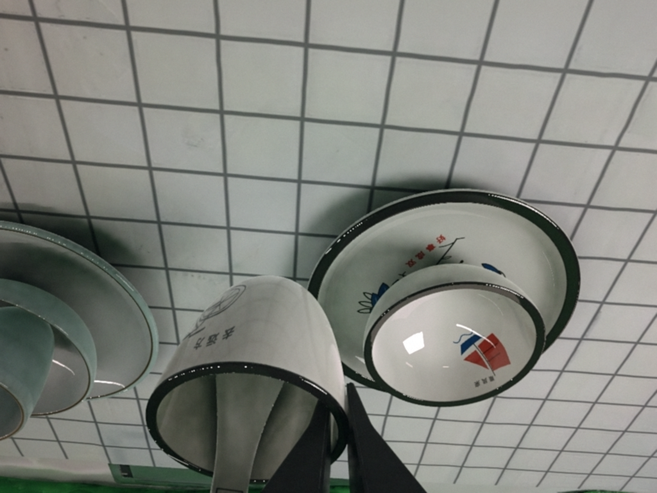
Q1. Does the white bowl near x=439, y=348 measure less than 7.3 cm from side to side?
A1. No.

